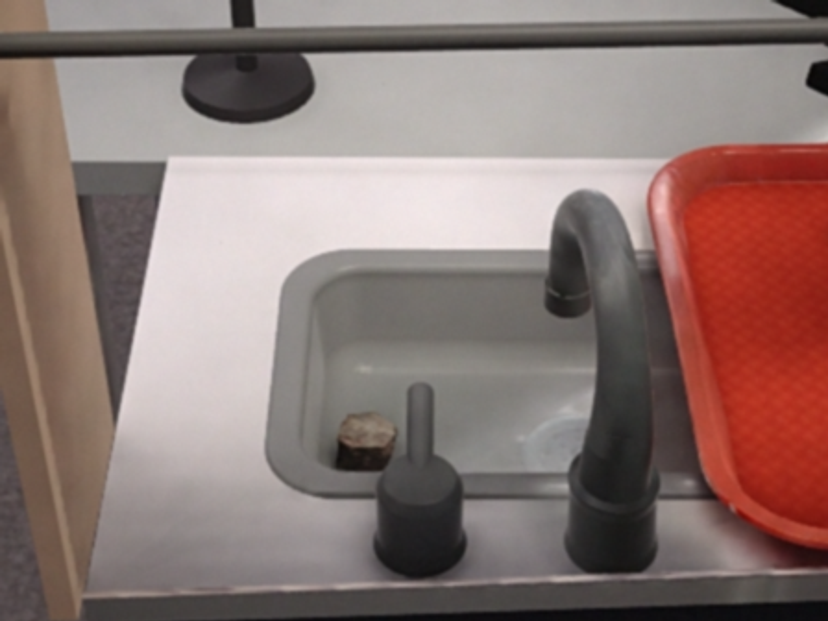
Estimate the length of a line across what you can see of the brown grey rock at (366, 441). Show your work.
Real span: about 2.8 cm
Endpoints: (338, 441), (395, 441)
Span in the image = 395 - 338 = 57 px
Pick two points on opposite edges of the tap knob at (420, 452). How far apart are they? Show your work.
Real span: about 8.6 cm
Endpoints: (420, 383), (420, 578)
Span in the image = 578 - 383 = 195 px
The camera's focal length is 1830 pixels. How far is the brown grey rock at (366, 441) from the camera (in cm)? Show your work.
Depth = focal length * real span / span in the image = 1830 * 2.8 / 57 = 89.9 cm
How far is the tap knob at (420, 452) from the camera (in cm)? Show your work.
Depth = focal length * real span / span in the image = 1830 * 8.6 / 195 = 80.7 cm
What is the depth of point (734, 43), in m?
0.63
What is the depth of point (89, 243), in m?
1.12
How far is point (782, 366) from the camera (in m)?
0.90
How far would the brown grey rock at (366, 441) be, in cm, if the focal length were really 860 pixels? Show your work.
Depth = focal length * real span / span in the image = 860 * 2.8 / 57 = 42.2 cm
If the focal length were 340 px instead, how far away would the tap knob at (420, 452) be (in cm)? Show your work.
Depth = focal length * real span / span in the image = 340 * 8.6 / 195 = 15.0 cm
